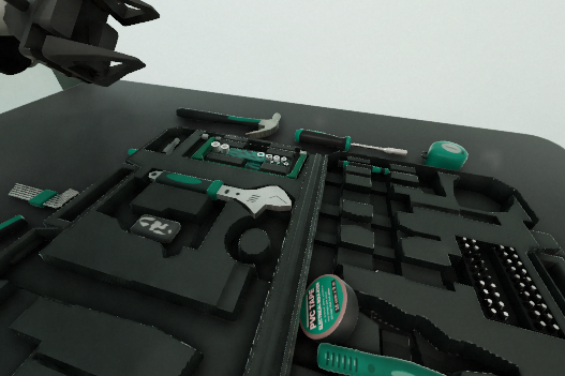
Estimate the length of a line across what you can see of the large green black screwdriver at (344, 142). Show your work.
Real size ≈ 20.2 cm
Edges: (295, 135), (406, 153)
Size in the image = sqrt((406 - 295)^2 + (153 - 135)^2) = 112 px
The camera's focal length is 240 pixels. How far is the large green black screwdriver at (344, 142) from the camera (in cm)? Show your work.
Depth = focal length * real size / size in the image = 240 * 20.2 / 112 = 43.3 cm
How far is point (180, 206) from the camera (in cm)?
28.3
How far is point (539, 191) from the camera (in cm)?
37.7
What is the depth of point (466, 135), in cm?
51.0
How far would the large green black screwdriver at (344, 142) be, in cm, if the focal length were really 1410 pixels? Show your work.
Depth = focal length * real size / size in the image = 1410 * 20.2 / 112 = 254.3 cm
